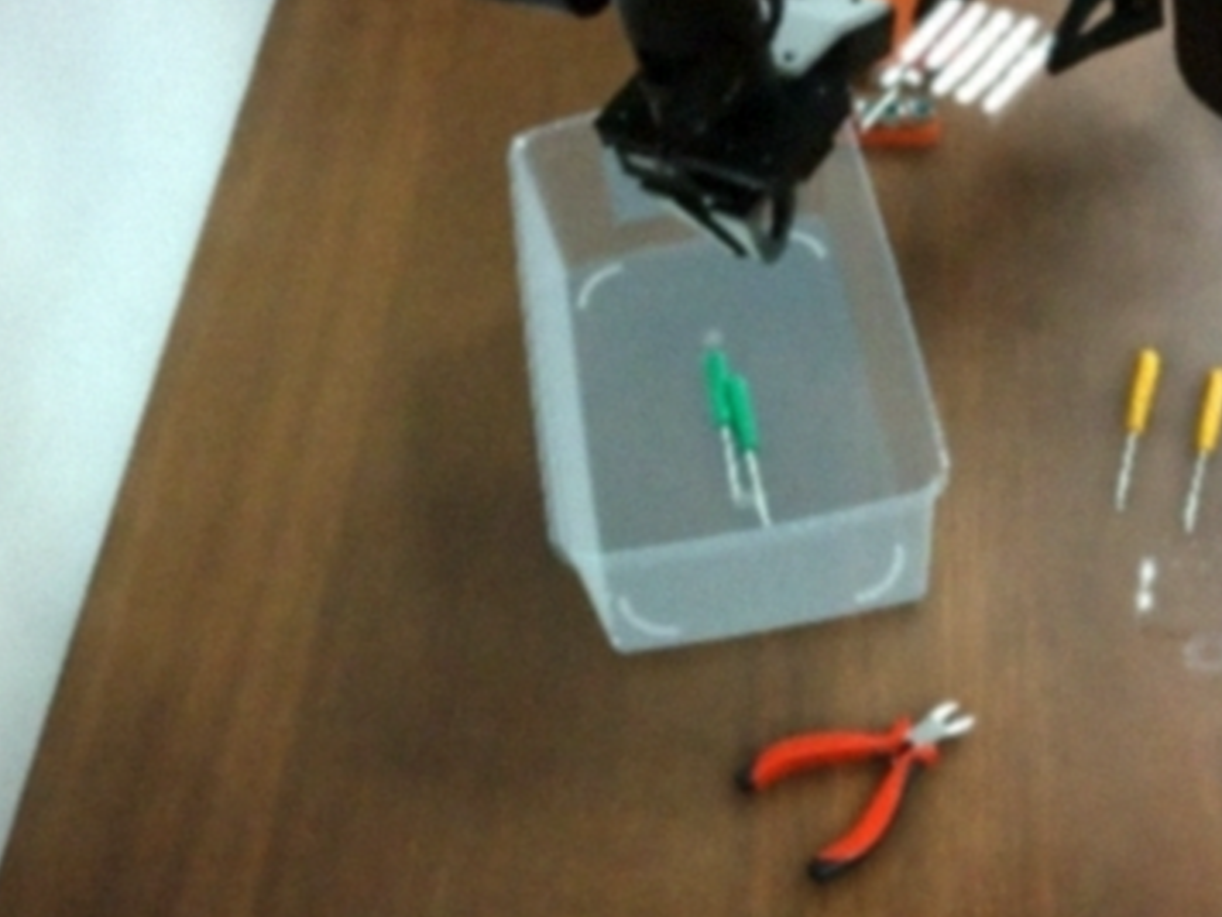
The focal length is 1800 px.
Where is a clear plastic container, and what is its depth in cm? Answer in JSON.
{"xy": [588, 248], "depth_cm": 108.0}
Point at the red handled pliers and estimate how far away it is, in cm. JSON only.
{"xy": [925, 733], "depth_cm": 83.5}
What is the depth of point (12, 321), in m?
0.960
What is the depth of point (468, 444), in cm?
102.6
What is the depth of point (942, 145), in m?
1.076
